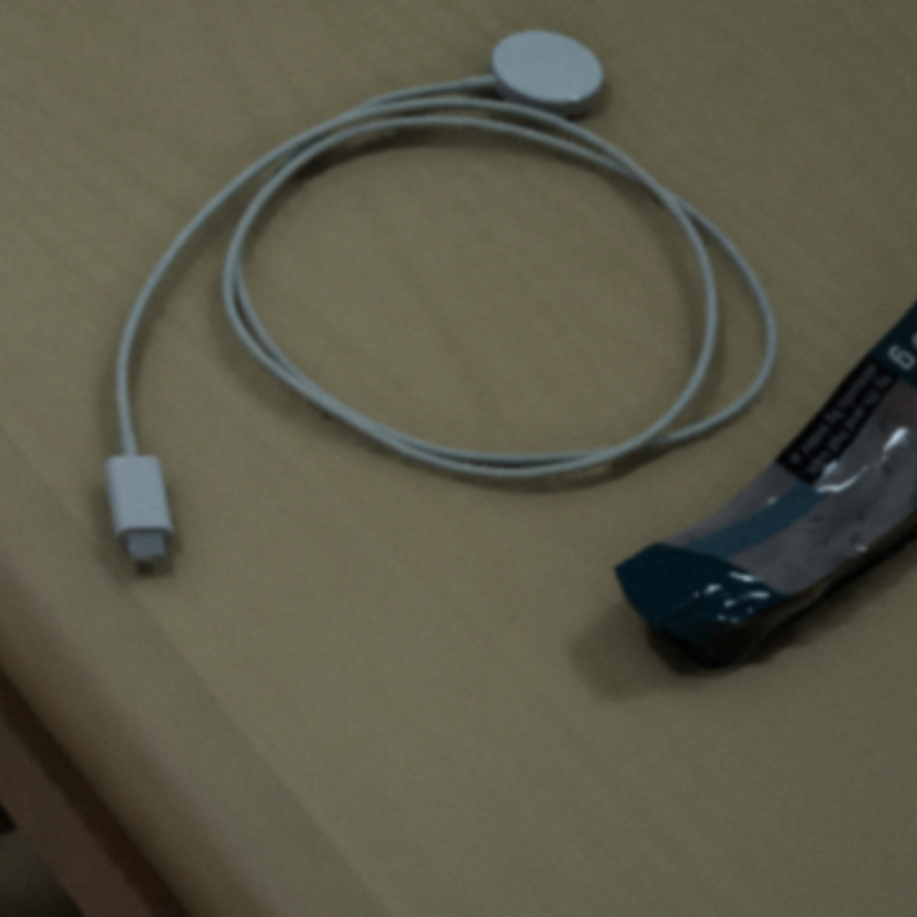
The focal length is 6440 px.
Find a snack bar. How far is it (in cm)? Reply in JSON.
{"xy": [811, 515], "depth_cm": 144.0}
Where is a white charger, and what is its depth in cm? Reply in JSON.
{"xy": [533, 72], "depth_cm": 155.6}
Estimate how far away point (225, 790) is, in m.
1.375
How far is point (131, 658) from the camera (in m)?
1.402
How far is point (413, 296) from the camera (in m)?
1.501
